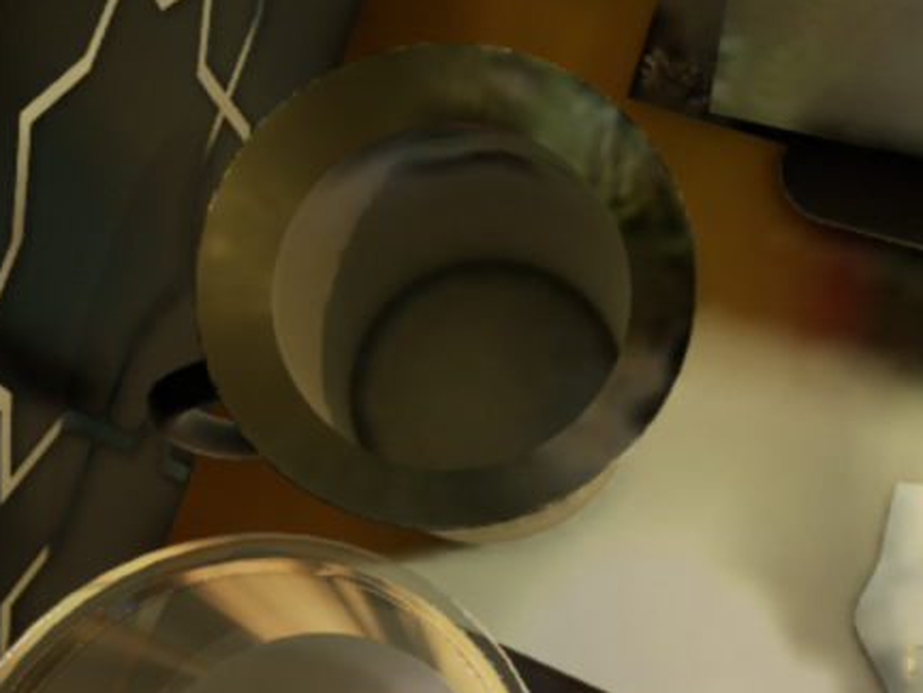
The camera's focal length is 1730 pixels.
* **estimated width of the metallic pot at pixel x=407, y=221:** 0.131 m
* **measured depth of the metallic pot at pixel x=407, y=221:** 0.559 m
